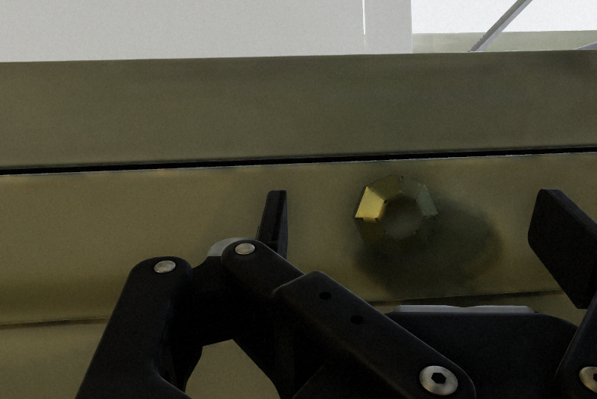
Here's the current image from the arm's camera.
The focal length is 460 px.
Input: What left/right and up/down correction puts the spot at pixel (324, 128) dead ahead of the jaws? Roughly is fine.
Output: Move 3 cm left and 2 cm up to align with the spot at pixel (324, 128).
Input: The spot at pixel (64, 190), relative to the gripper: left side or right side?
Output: Left!
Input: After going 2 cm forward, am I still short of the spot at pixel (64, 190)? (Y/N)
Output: N
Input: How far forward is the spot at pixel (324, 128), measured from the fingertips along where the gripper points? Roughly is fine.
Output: About 3 cm along the axis.
